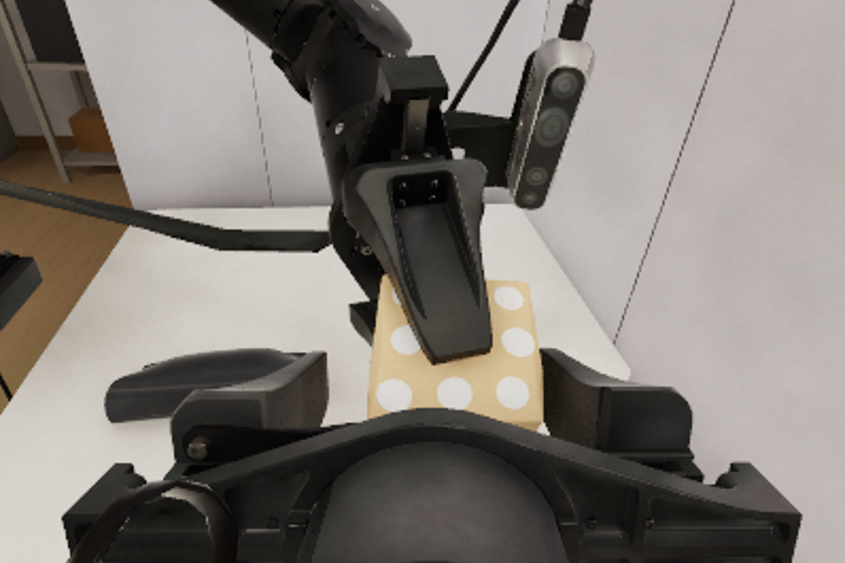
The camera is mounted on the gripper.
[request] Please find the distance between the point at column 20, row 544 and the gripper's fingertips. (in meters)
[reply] 0.353
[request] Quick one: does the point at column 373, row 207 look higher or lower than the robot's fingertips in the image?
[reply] higher
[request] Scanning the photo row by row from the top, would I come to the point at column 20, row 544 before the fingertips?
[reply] no
